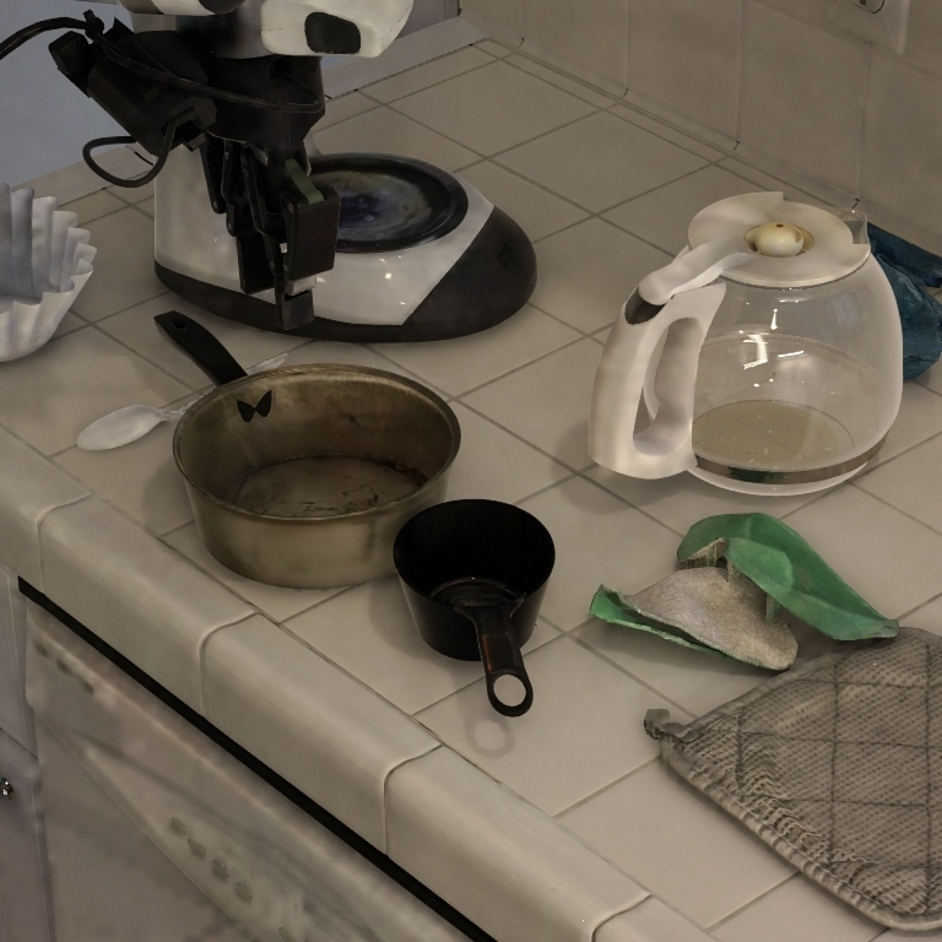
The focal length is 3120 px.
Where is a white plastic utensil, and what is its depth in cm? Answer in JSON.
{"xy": [135, 421], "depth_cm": 186.5}
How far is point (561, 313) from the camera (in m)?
1.99
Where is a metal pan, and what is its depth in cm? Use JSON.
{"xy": [315, 497], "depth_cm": 181.2}
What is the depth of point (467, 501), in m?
1.73
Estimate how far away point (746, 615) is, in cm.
168.6
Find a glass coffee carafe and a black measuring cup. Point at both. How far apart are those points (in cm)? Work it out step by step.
Glass coffee carafe: at (748, 337), depth: about 174.4 cm
Black measuring cup: at (477, 588), depth: about 173.2 cm
Gap in the image plane: about 20.6 cm
Depth gap = 174.4 - 173.2 = 1.2 cm
Straight-line distance = sqrt(gap in the image plane^2 + depth gap^2) = sqrt(20.6^2 + 1.2^2) = 20.6 cm
